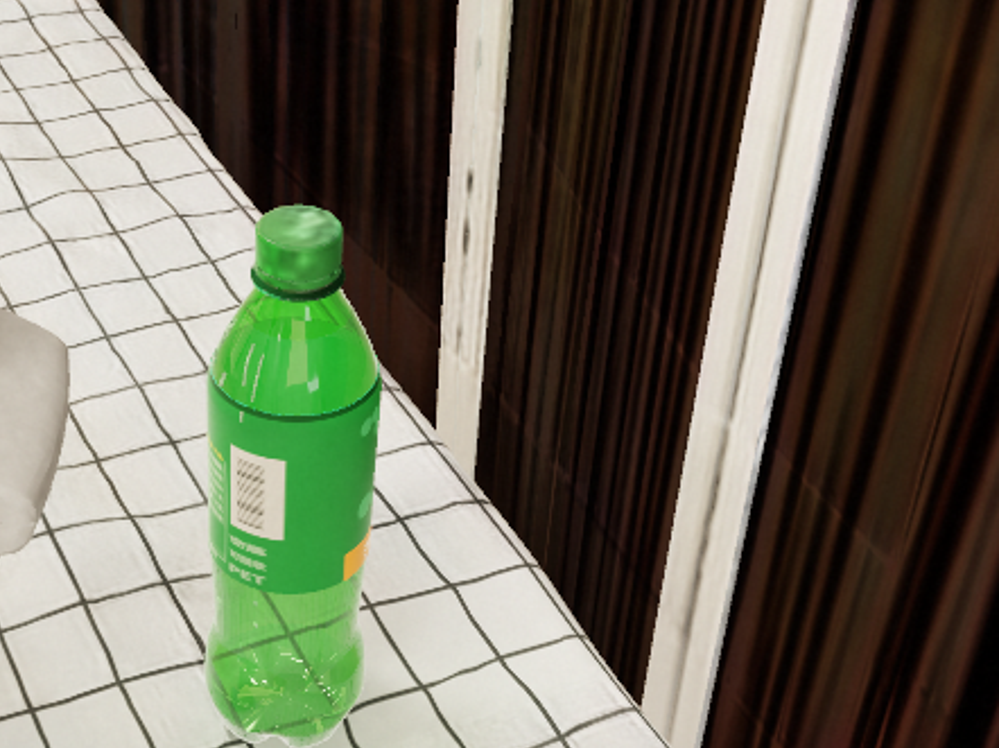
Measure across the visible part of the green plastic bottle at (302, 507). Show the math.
Physical size ≈ 6.0 cm
Edge pixels: (208, 507), (372, 508)
Size in the image = √((372 - 208)² + (508 - 507)²) = 164 px
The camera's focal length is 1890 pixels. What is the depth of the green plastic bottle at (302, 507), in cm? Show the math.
Distance = focal length · physical size / size in the image = 1890 · 6.0 / 164 = 69.1 cm
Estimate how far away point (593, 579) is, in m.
1.373
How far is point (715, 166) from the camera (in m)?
1.078
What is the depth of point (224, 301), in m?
1.008
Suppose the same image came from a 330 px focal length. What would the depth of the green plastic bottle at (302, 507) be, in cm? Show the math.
Distance = focal length · physical size / size in the image = 330 · 6.0 / 164 = 12.1 cm
